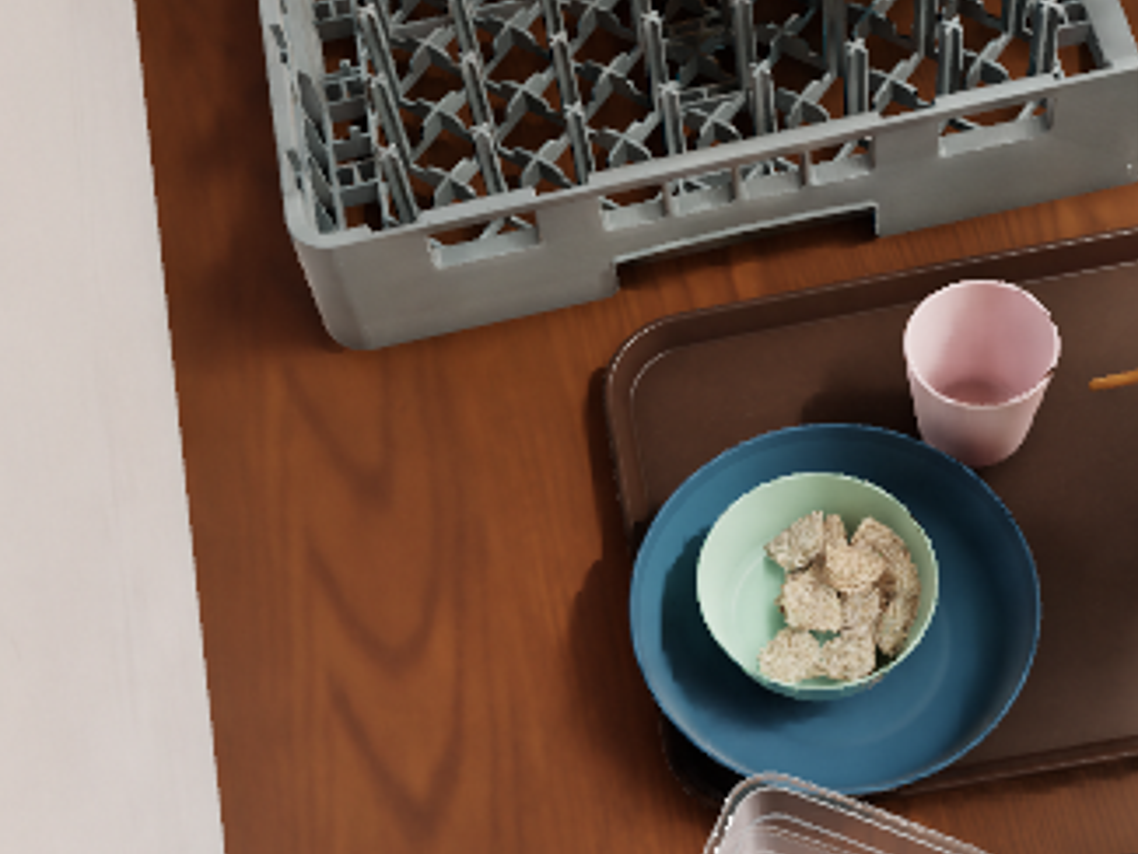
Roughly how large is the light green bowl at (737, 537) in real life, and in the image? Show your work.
Actual size ≈ 11.8 cm
Edge pixels: (735, 664), (899, 500)
Size in pixels = √((899 - 735)² + (664 - 500)²) = 232 px
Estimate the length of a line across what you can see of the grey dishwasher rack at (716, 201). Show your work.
Actual size ≈ 50.2 cm
Edge pixels: (273, 123), (1123, 17)
Size in pixels = √((1123 - 273)² + (123 - 17)²) = 857 px
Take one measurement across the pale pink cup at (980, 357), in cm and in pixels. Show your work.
Actual size ≈ 9.8 cm
Edge pixels: (980, 280), (980, 465)
Size in pixels = 465 - 280 = 185 px
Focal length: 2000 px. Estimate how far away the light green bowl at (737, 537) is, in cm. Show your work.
Depth = focal length · actual size / size in pixels = 2000 · 11.8 / 232 = 101.7 cm
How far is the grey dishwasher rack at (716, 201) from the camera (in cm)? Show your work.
Depth = focal length · actual size / size in pixels = 2000 · 50.2 / 857 = 117.2 cm
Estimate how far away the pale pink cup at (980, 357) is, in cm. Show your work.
Depth = focal length · actual size / size in pixels = 2000 · 9.8 / 185 = 105.9 cm
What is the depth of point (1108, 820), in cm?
97.5
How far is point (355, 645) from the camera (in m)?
1.08
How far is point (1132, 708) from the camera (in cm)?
99.4
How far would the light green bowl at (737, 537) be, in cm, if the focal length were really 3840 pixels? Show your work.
Depth = focal length · actual size / size in pixels = 3840 · 11.8 / 232 = 195.3 cm
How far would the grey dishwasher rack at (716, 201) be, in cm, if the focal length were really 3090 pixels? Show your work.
Depth = focal length · actual size / size in pixels = 3090 · 50.2 / 857 = 181.0 cm
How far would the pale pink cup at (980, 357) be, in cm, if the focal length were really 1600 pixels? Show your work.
Depth = focal length · actual size / size in pixels = 1600 · 9.8 / 185 = 84.8 cm
